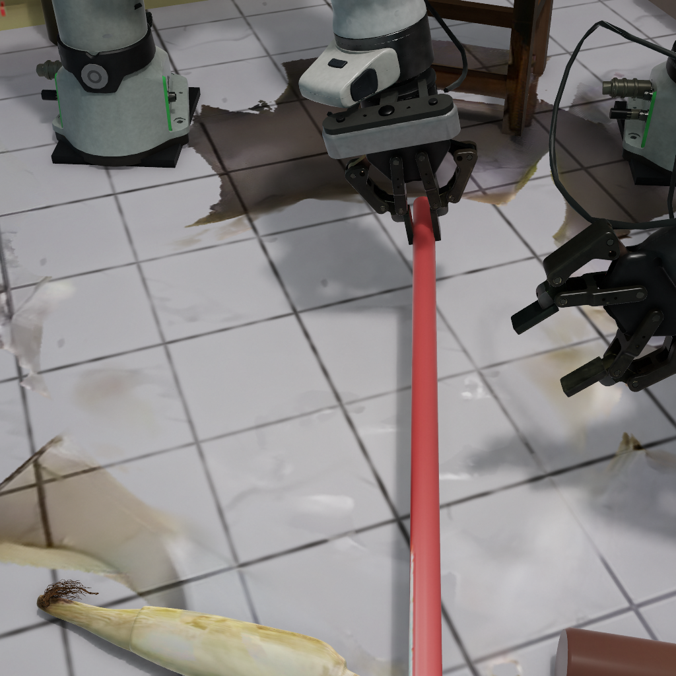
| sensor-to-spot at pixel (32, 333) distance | 1062 mm. |
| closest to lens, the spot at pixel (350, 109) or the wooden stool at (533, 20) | The spot at pixel (350, 109). |
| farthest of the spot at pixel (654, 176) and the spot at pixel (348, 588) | The spot at pixel (654, 176). |
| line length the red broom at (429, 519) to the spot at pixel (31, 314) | 550 mm. |
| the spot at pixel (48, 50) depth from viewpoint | 1551 mm. |
